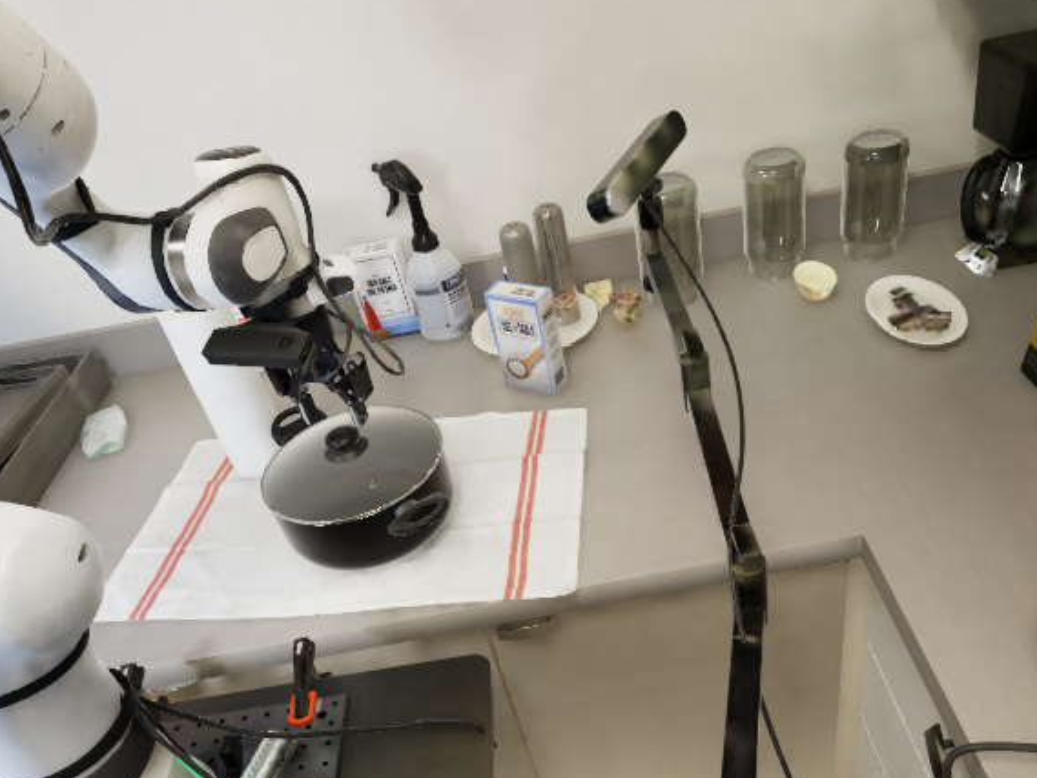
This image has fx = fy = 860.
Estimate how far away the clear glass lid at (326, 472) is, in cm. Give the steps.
True size ~ 24.6 cm
Edges: (262, 494), (442, 434)
Size in pixels = sqrt((442 - 262)**2 + (494 - 434)**2) = 190 px
Distance = focal length * true size / size in pixels = 860 * 24.6 / 190 = 111.3 cm
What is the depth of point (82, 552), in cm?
58.8
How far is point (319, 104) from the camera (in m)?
1.411
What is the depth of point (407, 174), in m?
1.419
